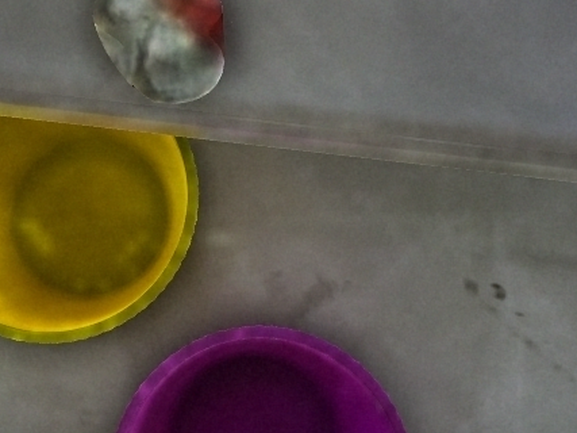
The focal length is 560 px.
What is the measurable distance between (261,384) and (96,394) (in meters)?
0.042

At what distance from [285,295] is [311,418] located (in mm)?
31

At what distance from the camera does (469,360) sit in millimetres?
151

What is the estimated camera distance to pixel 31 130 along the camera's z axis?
0.131m

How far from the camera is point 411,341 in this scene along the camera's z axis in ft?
0.490

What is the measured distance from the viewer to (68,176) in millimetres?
141

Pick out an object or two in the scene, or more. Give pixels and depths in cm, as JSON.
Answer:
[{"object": "small oval scrap", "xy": [180, 4], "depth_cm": 7.5}]

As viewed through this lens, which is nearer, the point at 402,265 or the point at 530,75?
the point at 530,75

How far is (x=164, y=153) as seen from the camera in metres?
0.133

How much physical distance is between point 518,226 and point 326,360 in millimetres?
68

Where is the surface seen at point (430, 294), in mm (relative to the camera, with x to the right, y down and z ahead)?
(37, 20, 152)

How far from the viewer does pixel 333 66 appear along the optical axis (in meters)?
0.079

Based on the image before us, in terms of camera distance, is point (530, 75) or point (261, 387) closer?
point (530, 75)

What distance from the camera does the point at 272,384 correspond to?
140 millimetres

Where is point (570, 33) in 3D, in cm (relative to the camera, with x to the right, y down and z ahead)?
(3.9, -2.6, 8.4)

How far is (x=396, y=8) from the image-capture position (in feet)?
0.267
